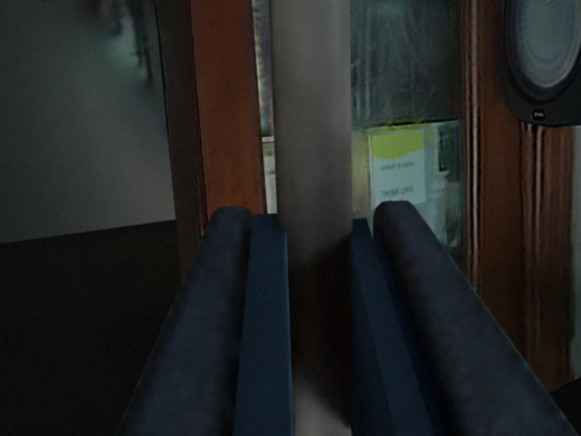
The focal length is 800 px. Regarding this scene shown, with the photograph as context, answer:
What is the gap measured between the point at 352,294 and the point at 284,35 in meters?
0.02

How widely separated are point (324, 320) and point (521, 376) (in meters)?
0.03

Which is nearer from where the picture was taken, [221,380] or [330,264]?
[221,380]

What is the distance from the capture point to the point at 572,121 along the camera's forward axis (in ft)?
3.67

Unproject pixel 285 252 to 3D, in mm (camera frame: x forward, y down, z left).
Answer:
(66, 3, 0)

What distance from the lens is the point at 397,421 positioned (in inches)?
1.71

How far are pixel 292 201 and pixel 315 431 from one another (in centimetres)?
2.3

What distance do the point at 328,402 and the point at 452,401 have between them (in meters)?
0.04

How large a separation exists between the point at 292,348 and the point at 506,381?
3.3cm

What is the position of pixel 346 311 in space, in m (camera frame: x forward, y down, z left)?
(0.074, 0.009, -0.005)

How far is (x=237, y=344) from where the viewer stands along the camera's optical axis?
0.167 feet

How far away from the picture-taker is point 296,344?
0.245 feet

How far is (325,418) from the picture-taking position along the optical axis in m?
0.08

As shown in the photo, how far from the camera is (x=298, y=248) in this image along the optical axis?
71 mm

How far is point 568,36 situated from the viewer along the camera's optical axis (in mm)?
1102

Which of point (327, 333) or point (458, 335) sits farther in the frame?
point (327, 333)

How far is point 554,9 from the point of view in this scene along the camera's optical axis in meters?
1.14

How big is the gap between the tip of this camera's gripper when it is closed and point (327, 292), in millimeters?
7

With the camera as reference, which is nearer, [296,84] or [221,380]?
[221,380]

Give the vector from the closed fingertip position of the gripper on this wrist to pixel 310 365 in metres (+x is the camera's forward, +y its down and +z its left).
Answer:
(-0.004, 0.004, 0.001)

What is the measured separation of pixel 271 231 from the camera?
2.76 inches

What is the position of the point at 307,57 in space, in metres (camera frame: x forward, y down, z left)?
(0.066, -0.013, -0.001)
